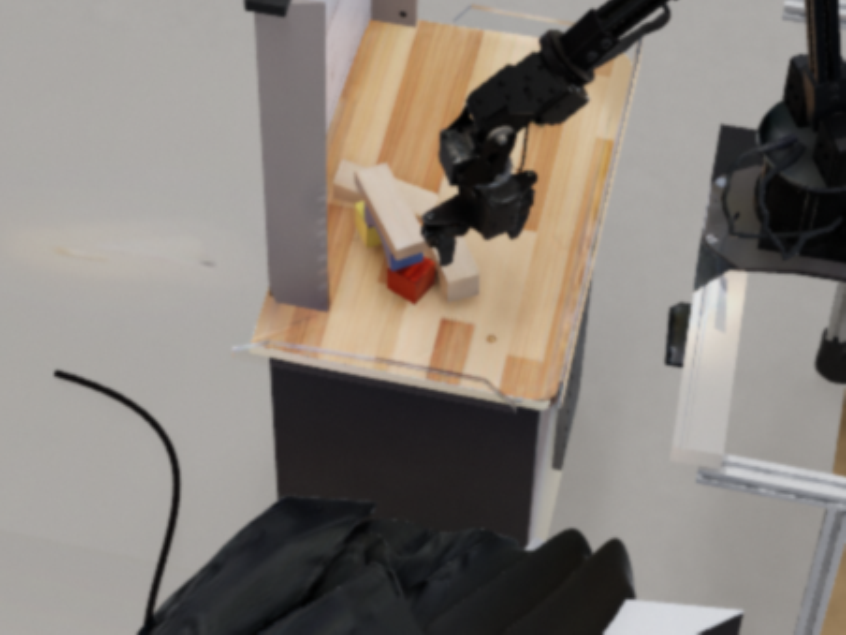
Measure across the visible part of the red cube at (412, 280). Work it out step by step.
Actual span ≈ 3.8 cm
Edge pixels: (387, 280), (433, 280)
Apparent span = 433 - 387 = 46 px
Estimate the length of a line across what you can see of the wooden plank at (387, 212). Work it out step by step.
Actual span ≈ 3.1 cm
Edge pixels: (374, 220), (407, 202)
Apparent span = √((407 - 374)² + (220 - 202)²) = 38 px
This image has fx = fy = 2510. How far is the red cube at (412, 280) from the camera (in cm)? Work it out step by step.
Distance = focal length · actual span / apparent span = 2510 · 3.8 / 46 = 207.3 cm
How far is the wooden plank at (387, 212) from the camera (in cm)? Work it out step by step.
Distance = focal length · actual span / apparent span = 2510 · 3.1 / 38 = 204.8 cm
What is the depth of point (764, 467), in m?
1.97
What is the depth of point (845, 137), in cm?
194.8
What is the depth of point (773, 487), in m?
1.97
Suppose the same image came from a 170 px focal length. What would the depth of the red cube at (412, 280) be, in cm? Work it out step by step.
Distance = focal length · actual span / apparent span = 170 · 3.8 / 46 = 14.0 cm
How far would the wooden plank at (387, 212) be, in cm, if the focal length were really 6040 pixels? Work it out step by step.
Distance = focal length · actual span / apparent span = 6040 · 3.1 / 38 = 492.7 cm
